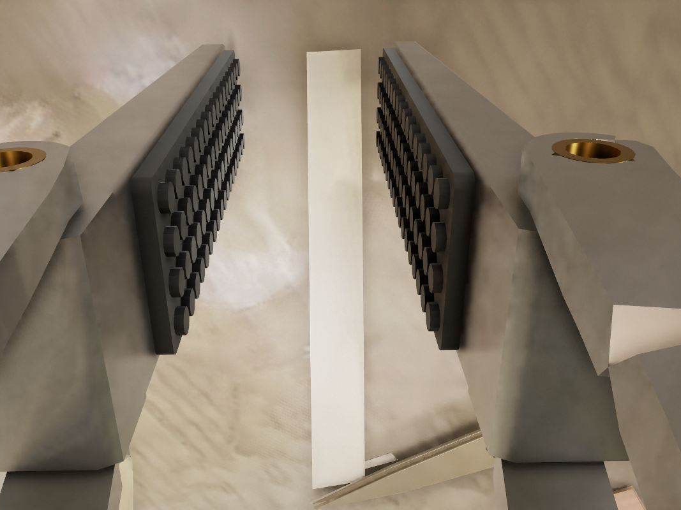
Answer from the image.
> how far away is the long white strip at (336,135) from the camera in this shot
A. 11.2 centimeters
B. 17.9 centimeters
B
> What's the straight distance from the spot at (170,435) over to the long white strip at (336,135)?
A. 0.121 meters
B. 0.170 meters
A
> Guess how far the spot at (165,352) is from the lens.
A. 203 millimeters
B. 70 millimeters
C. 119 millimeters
B
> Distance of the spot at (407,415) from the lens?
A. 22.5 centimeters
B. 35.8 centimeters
A
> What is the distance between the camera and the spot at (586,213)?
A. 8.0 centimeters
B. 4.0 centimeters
B
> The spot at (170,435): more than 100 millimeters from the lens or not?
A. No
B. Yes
B
